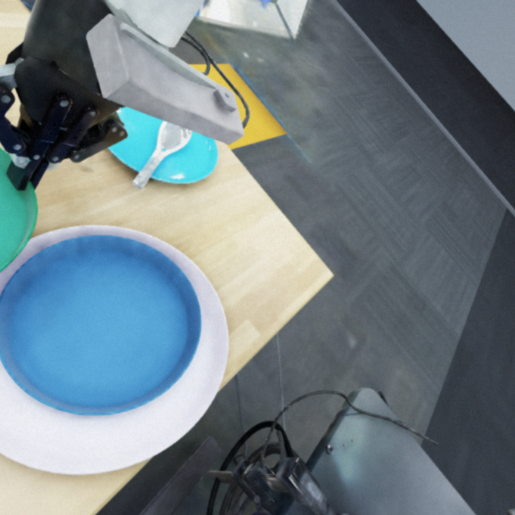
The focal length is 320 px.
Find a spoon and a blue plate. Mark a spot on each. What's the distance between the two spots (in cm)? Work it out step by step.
Spoon: pixel (172, 141), depth ≈ 48.8 cm
Blue plate: pixel (60, 352), depth ≈ 30.5 cm
Offset in the image plane ≈ 27.7 cm
Depth offset = 48.8 - 30.5 = 18.3 cm
Straight-line distance = sqrt(offset in the image plane^2 + depth offset^2) = sqrt(27.7^2 + 18.3^2) = 33.2 cm
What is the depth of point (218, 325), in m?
0.388
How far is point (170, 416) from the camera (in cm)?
32.7
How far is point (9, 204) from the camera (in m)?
0.295
